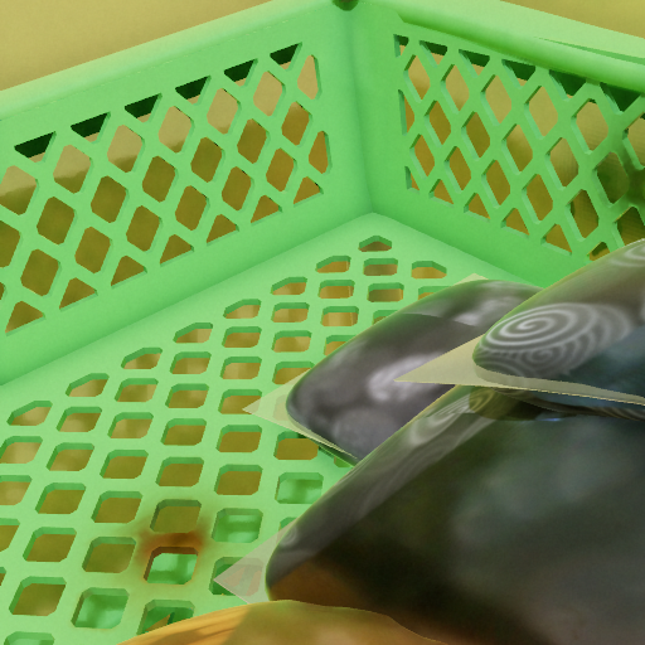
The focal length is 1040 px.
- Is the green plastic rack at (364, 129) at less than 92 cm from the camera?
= Yes.
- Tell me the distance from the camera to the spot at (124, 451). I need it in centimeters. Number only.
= 35.2
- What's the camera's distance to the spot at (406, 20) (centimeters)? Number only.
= 42.6
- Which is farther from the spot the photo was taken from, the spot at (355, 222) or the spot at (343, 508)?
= spot at (355, 222)
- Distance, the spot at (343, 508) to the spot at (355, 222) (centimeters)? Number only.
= 22.9
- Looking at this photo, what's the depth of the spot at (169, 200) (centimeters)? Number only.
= 42.1
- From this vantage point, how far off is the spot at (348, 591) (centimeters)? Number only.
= 24.1
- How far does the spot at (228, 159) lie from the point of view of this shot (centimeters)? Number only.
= 43.2
